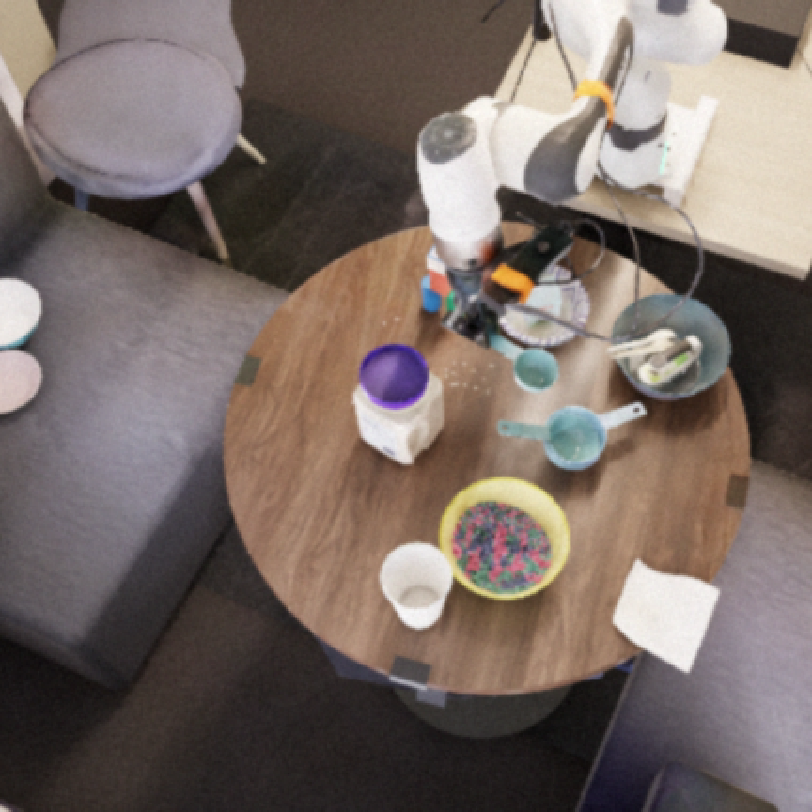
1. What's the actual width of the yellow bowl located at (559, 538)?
The physical width of the yellow bowl located at (559, 538) comes out to 0.17 meters.
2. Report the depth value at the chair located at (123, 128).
The depth of the chair located at (123, 128) is 2.70 meters.
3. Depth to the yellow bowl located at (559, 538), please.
From the viewpoint of this photo, the yellow bowl located at (559, 538) is 1.49 meters away.
